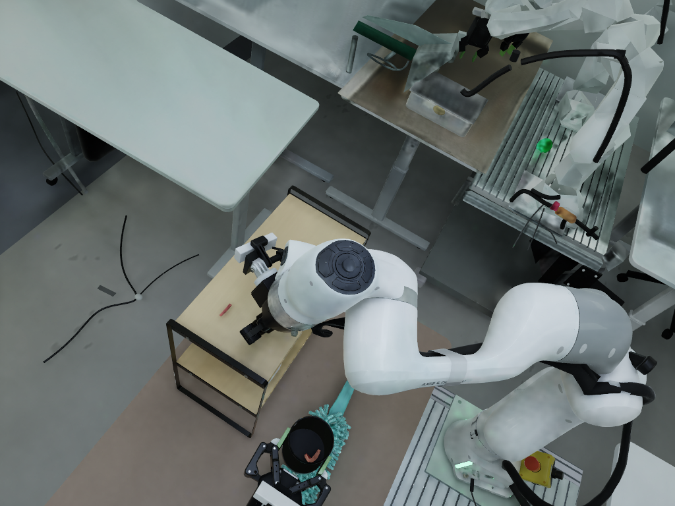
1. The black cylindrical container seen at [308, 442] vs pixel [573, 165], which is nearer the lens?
black cylindrical container seen at [308, 442]
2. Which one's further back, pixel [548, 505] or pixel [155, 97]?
pixel [155, 97]
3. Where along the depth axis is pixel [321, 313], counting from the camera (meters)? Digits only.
0.62
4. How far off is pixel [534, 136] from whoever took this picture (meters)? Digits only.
2.18
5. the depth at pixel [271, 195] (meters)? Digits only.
2.64
